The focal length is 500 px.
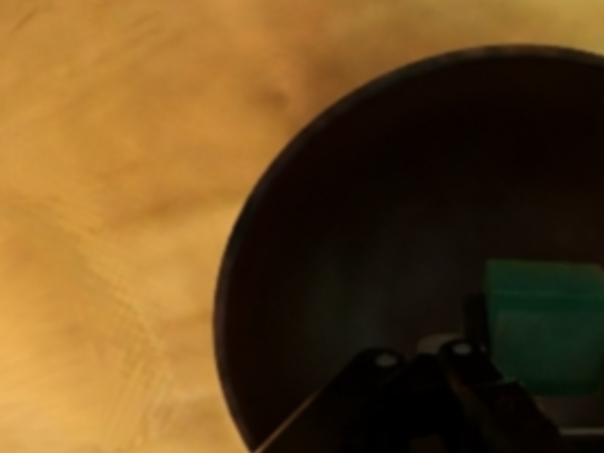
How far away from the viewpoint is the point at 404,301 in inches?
7.18

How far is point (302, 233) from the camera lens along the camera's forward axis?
156 mm

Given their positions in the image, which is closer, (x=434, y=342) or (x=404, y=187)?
(x=434, y=342)

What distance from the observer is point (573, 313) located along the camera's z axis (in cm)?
12.6

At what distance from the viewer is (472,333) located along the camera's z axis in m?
0.125

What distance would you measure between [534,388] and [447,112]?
0.290 feet

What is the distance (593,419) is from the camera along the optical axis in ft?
0.526

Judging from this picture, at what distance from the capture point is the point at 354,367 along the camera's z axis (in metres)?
0.110

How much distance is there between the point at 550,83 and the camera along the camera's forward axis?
11.2 centimetres

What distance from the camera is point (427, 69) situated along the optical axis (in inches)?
4.08

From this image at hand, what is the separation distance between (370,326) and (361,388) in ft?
0.271

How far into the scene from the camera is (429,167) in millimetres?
161

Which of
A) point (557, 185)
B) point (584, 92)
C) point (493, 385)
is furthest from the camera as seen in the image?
point (557, 185)

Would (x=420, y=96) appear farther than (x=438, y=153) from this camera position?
No

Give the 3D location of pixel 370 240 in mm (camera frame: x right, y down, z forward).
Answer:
(24, 5, 174)

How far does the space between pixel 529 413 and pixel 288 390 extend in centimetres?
9.7

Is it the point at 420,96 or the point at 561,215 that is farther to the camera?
the point at 561,215

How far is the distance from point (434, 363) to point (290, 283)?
0.059 meters

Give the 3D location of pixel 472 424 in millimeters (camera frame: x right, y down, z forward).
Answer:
(32, 38, 87)

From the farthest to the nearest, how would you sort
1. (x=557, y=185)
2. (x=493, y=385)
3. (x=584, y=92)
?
(x=557, y=185), (x=584, y=92), (x=493, y=385)

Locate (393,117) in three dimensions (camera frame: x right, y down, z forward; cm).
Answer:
(2.3, -2.9, 13.1)

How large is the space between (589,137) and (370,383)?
0.101 meters

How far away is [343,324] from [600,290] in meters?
0.092
